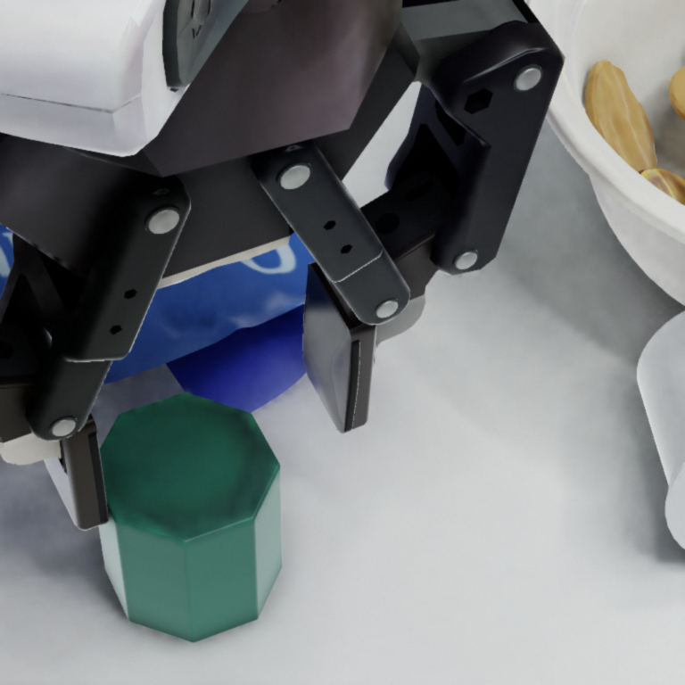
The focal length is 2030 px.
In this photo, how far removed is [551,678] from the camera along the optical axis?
0.44 m

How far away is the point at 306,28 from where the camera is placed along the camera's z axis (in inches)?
11.98

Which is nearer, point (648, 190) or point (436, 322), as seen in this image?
point (648, 190)

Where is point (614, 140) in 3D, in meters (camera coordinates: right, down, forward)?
(0.068, -0.050, 0.507)

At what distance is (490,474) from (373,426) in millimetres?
31

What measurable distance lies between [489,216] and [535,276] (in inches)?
4.73

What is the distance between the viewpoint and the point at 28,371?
38.5 cm

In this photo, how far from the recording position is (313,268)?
42.3 cm

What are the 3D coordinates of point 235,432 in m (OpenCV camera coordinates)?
(-0.023, 0.019, 0.435)

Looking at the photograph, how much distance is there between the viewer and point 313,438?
48.4 cm

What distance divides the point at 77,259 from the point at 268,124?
0.06m

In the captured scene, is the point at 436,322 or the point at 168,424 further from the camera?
the point at 436,322

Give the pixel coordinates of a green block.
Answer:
[204,488]

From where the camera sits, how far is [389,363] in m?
0.50

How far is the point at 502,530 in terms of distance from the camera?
0.47 meters

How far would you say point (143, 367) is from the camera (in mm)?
450

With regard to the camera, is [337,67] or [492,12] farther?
[492,12]

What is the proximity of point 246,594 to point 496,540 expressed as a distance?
6.2cm
